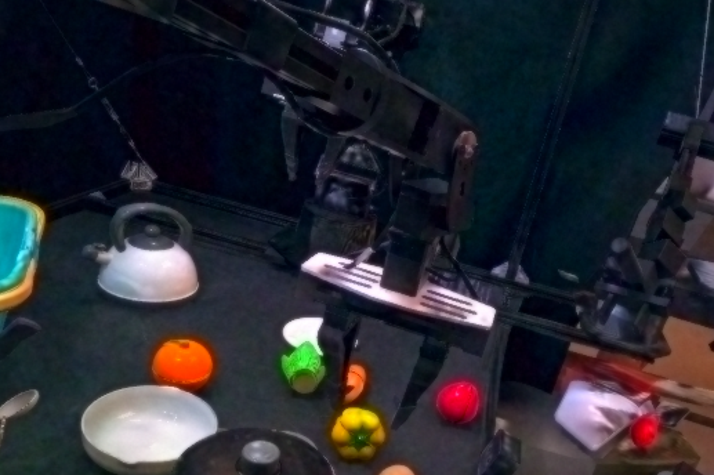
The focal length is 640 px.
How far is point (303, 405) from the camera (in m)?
0.721
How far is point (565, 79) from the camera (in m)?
1.066
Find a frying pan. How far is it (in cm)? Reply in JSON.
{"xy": [147, 450], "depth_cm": 59.2}
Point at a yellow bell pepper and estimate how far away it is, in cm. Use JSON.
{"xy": [358, 425], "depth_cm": 63.5}
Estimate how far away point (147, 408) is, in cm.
63.5
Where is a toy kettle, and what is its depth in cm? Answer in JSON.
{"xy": [129, 275], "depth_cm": 81.1}
